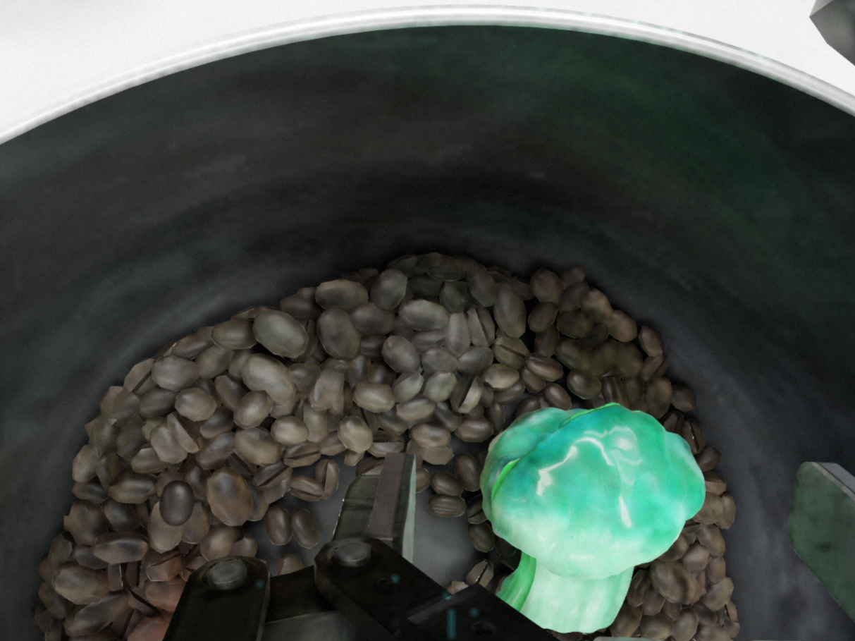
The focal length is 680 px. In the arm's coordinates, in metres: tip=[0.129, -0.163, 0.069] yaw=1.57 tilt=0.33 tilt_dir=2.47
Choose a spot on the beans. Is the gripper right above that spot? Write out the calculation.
Beans: at (459, 383)
Where the gripper would land: (551, 447)
Error right in the image: about -0.029 m
Error up in the image: about 0.019 m
Image right, in the arm's axes = (cos(yaw), sin(yaw)) = (cos(1.57), sin(1.57)) = (0.001, 1.000)
Image up, in the arm's axes = (-sin(yaw), cos(yaw)) = (-1.000, 0.001)
Move = error right * image right + error up * image up = -0.029 * (0.001, 1.000) + 0.019 * (-1.000, 0.001) = (-0.019, -0.029) m
New position = tip + move = (0.129, -0.163) + (-0.019, -0.029) = (0.110, -0.192) m
Length of the move = sqrt((-0.019)^2 + (-0.029)^2) = 0.035 m
Lined up (within 0.02 m)? 0.035 >= 0.02, so no
